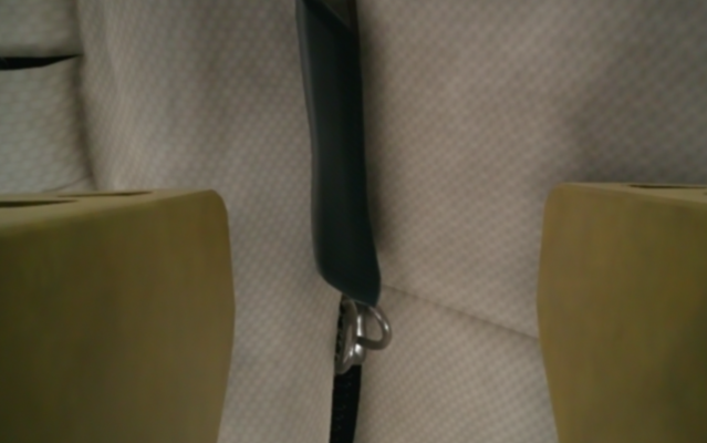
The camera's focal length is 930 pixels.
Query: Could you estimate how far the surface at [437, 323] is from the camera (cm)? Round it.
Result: 11 centimeters
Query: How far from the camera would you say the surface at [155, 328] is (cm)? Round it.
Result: 6 centimeters
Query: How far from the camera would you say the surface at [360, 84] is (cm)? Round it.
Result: 8 centimeters
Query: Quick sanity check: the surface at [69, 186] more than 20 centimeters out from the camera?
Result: no
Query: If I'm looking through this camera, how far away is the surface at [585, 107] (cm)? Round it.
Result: 8 centimeters
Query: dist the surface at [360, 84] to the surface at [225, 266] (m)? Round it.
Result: 0.02 meters
